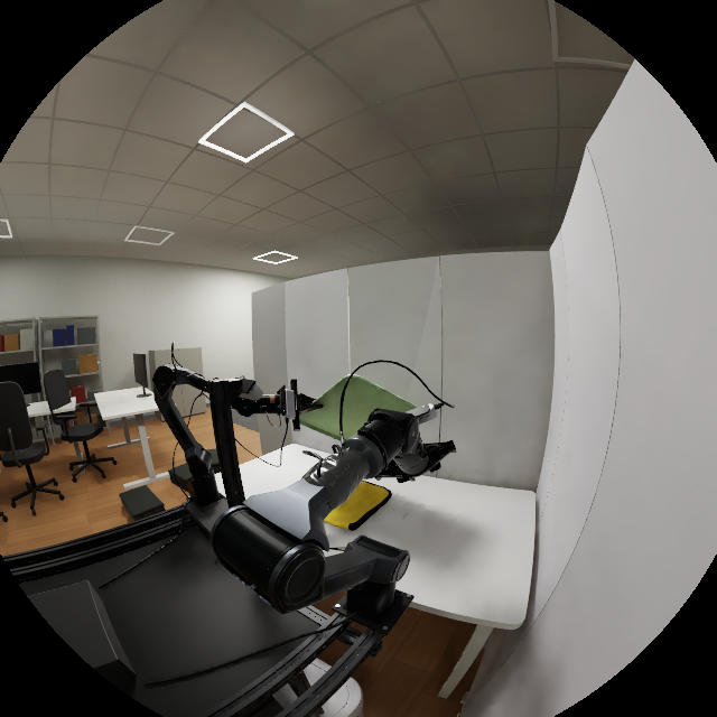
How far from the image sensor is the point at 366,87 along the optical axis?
1.116 metres

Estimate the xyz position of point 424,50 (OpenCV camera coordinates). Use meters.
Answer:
(0.337, -1.580, 0.786)

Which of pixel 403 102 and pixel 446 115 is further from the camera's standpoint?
pixel 446 115

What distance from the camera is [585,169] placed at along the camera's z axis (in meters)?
0.274

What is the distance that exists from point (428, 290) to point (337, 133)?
1.559 m

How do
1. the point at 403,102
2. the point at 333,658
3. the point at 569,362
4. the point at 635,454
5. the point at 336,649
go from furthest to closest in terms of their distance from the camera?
1. the point at 403,102
2. the point at 336,649
3. the point at 333,658
4. the point at 569,362
5. the point at 635,454

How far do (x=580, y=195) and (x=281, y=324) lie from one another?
1377mm

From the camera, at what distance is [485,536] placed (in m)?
0.627

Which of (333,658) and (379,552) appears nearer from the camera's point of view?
(379,552)

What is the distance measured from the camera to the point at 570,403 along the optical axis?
0.543 metres

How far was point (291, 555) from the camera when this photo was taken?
0.167 metres

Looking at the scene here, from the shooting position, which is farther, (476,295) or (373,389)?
(476,295)

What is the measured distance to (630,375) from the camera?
0.764ft

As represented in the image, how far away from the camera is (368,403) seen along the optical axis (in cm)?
80.7

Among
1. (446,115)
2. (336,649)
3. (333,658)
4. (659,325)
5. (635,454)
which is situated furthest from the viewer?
(446,115)

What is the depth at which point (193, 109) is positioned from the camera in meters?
1.050

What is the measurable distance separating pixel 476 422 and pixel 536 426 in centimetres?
22.4

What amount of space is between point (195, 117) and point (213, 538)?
218.7 centimetres

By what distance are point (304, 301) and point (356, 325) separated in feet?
1.088

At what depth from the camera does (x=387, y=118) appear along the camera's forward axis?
141.1 cm

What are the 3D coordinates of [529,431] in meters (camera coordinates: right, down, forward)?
(0.606, 0.260, 0.848)

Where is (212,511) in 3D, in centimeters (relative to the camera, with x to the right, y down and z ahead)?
(-42.9, 44.9, 66.3)

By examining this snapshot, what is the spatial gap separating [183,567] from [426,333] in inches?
42.14
